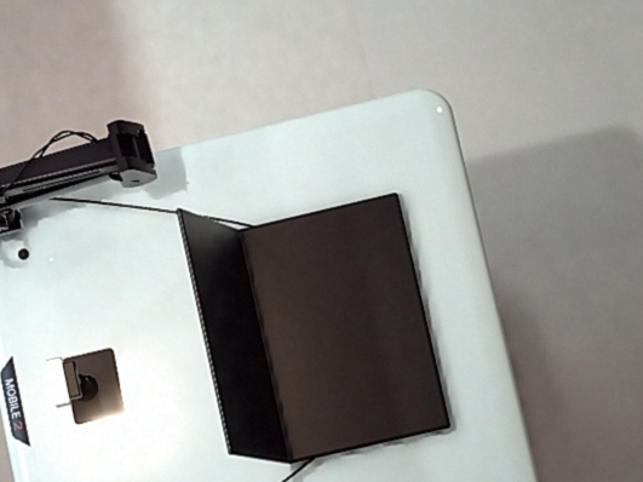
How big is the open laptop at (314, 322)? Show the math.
Real span: about 38.0 cm
Edge pixels: (291, 216), (342, 452)
Span in the image = sqrt((342 - 291)^2 + (452 - 216)^2) = 241 px
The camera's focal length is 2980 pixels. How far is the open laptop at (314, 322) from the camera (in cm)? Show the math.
Distance = focal length * real span / span in the image = 2980 * 38.0 / 241 = 469.9 cm
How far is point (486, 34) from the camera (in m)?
5.446
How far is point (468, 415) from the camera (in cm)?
459.3
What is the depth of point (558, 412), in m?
5.323
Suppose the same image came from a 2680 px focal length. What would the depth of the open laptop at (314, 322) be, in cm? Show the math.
Distance = focal length * real span / span in the image = 2680 * 38.0 / 241 = 422.6 cm
